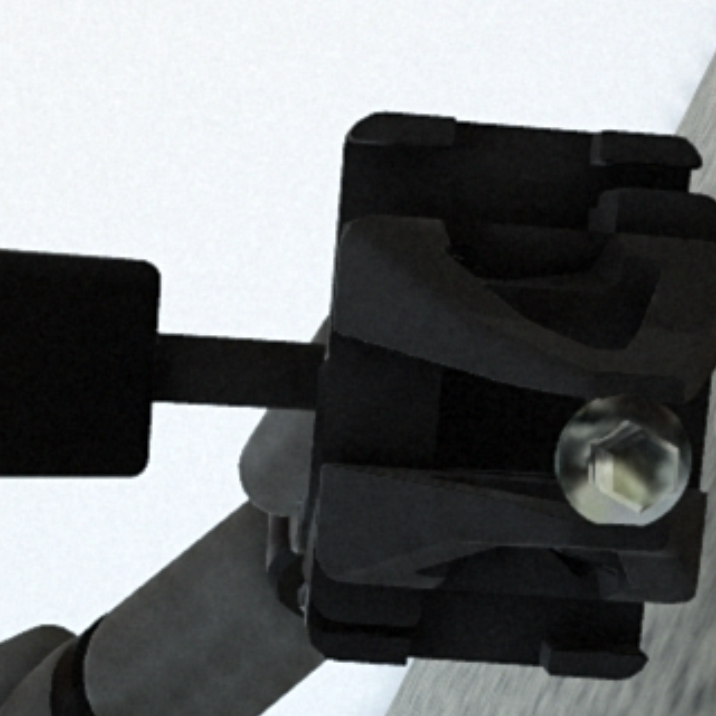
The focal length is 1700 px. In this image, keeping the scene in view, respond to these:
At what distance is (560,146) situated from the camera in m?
0.321

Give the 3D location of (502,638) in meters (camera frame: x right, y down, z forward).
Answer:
(0.028, 0.054, 0.326)

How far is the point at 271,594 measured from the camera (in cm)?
49.2

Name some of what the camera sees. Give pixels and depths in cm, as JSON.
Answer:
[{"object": "small silver bolt", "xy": [636, 470], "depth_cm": 21.9}]

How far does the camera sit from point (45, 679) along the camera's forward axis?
1.957 ft

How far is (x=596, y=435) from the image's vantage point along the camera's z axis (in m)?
0.227

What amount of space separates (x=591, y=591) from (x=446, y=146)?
0.084 m

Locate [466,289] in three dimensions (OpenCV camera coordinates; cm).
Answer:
(1.7, -1.0, 26.4)

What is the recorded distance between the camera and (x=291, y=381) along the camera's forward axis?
1.097 feet

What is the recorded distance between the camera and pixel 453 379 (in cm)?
32.2

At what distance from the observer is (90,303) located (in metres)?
0.312

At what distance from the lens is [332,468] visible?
0.290m

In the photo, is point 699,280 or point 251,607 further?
point 251,607

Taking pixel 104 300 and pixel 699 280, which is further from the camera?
pixel 104 300

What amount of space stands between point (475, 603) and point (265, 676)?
20.6 cm

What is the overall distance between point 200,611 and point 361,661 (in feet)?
0.672

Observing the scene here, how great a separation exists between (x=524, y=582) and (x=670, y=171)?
0.083 meters
